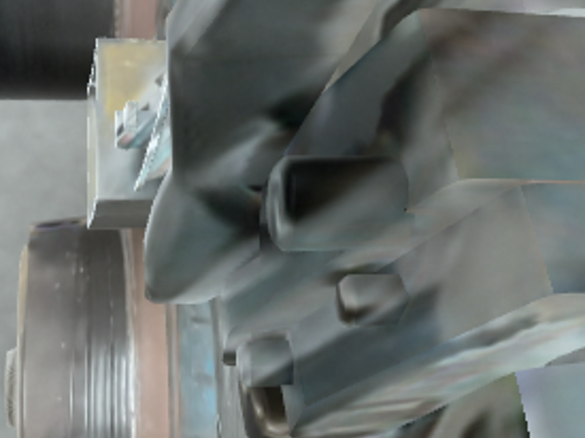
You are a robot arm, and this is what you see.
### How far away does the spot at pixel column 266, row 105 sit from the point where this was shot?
13 centimetres

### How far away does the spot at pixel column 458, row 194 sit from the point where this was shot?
14 centimetres

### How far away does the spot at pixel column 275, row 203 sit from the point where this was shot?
14 centimetres

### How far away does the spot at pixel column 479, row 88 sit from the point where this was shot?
14 centimetres

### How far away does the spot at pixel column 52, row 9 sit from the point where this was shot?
133 centimetres

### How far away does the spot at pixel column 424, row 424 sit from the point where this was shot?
13 centimetres

